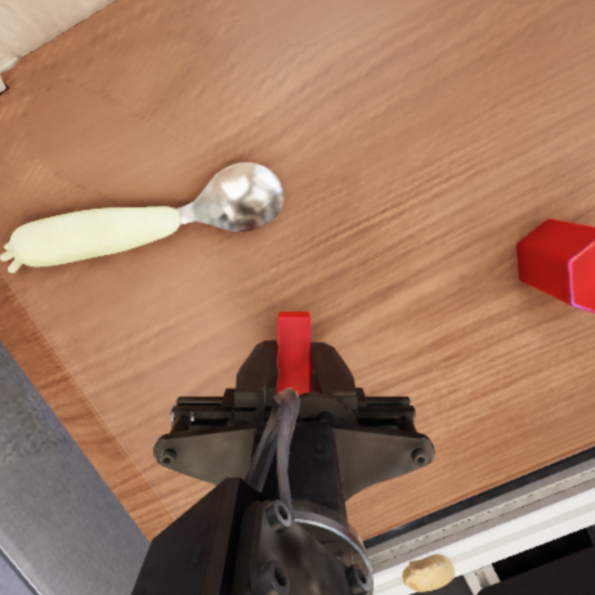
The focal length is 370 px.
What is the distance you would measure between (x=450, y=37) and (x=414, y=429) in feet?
0.58

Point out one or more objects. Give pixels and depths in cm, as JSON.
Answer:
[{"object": "red hexagonal prism", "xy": [557, 251], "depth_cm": 17.1}, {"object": "spoon", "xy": [72, 235], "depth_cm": 18.3}]

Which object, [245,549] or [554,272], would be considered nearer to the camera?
[245,549]

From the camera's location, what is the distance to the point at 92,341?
218mm

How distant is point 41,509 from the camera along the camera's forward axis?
29.5 centimetres

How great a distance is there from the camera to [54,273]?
20.4 cm

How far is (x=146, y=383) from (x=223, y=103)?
0.535 feet

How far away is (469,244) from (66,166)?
217mm

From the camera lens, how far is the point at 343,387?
6.23 inches

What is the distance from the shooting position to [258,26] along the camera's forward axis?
164mm

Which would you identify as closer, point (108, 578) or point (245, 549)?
point (245, 549)

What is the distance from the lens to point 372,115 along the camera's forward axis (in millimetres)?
177

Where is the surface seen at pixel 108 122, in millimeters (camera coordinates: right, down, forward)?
(-96, -89, 178)

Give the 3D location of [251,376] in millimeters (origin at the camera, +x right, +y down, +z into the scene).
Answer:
(-20, 32, 164)

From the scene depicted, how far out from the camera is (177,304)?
0.21 m

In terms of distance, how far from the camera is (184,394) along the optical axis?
229mm

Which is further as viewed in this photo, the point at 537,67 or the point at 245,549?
the point at 537,67

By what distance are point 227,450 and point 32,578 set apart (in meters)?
0.24
